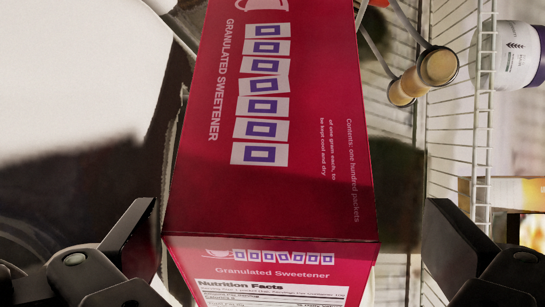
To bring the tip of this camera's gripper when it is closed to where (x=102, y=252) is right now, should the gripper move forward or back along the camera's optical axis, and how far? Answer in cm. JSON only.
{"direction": "back", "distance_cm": 5.0}

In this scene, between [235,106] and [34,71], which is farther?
[235,106]

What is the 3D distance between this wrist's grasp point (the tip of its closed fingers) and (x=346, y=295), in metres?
0.040

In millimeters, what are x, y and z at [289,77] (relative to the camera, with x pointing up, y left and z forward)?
(29, -6, 175)

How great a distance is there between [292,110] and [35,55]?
84 mm

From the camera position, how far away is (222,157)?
0.153m

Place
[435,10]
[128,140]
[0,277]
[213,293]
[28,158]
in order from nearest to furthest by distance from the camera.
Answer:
[0,277] < [28,158] < [128,140] < [213,293] < [435,10]

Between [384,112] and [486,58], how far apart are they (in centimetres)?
30.7

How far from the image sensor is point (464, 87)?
0.910 m

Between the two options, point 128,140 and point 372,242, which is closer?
point 372,242

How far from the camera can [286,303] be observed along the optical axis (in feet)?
0.593

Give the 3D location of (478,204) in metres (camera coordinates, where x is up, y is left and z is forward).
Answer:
(-0.068, -0.273, 0.600)

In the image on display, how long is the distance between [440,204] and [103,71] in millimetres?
113

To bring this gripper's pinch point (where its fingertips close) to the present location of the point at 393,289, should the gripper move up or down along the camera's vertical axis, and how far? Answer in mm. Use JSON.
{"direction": "down", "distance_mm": 262}

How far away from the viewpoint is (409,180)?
3.044ft

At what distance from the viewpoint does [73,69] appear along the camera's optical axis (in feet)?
0.446

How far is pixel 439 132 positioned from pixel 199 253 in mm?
855

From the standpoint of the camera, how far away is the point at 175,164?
0.501 feet

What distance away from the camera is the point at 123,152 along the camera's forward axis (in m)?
0.153

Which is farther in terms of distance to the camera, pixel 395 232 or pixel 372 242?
pixel 395 232

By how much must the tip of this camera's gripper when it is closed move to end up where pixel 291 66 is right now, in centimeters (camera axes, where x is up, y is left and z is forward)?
(5.4, -0.1, 2.0)

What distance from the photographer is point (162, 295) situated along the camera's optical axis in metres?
0.184

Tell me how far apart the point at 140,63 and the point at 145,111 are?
0.017 metres

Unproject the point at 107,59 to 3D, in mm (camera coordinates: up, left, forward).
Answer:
(31, 54, 148)

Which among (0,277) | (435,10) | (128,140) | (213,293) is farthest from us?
(435,10)

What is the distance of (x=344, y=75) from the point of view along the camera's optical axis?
6.84 inches

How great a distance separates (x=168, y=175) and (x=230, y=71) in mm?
50
